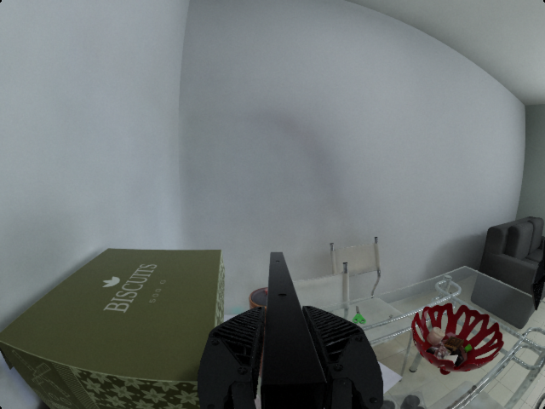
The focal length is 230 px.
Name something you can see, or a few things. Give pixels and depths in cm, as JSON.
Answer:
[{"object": "red basket", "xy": [468, 365], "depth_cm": 31.5}, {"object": "black metal bar", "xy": [290, 383], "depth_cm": 6.9}, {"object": "chair", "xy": [365, 256], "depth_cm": 139.6}]

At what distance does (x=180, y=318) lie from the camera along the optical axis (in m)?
0.18

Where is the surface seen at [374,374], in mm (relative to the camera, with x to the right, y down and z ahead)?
(44, 74, 76)

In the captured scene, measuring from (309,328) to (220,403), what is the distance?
76mm

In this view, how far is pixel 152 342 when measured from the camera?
0.14 metres

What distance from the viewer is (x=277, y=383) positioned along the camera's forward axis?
0.225ft

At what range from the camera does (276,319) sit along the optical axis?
13.2cm

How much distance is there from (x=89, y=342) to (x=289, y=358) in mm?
157

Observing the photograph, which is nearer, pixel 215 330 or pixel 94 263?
pixel 215 330

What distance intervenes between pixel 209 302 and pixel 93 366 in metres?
0.13

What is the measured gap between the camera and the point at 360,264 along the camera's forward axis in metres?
1.38

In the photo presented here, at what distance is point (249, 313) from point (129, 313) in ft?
0.41

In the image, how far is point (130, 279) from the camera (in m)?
0.24

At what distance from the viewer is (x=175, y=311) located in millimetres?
189

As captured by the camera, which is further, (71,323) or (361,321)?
(361,321)

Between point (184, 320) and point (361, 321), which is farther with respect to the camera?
point (361, 321)

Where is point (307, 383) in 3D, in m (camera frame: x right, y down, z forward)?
(0.013, 0.066, 0.068)

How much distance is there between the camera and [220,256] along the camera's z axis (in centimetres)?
34.0
